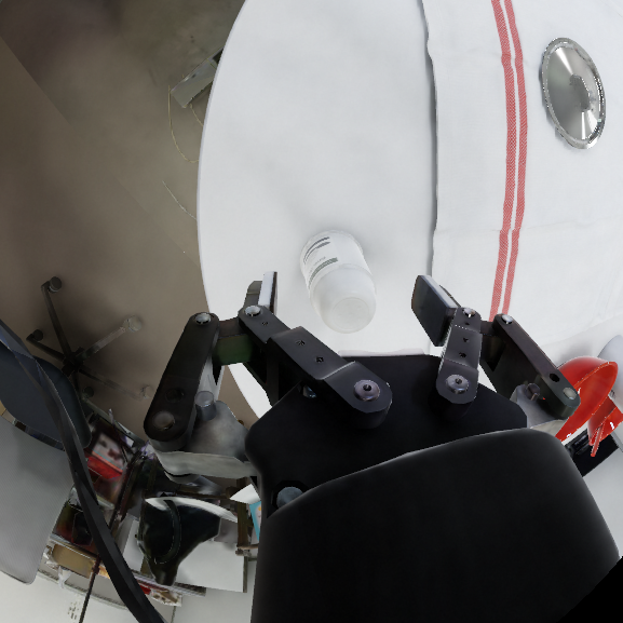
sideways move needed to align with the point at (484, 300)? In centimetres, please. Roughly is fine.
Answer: right by 14
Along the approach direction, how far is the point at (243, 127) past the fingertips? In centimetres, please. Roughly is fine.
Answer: 5
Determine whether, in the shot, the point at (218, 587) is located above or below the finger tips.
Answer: below
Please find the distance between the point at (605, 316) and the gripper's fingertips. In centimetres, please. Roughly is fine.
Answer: 38
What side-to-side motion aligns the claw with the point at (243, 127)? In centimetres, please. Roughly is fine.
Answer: left by 6
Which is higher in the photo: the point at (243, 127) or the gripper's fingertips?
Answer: the point at (243, 127)
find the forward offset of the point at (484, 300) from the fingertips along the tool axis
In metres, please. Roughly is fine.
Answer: 0.05
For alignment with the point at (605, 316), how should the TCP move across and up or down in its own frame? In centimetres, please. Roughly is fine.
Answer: right by 38, down by 7
